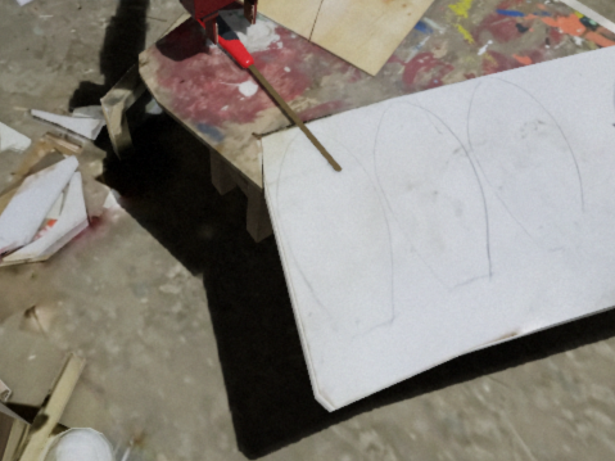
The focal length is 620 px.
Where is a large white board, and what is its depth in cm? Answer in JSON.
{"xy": [421, 266], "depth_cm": 75.9}
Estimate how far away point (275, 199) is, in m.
0.803
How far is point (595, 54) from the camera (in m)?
0.889
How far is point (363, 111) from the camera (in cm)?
85.8
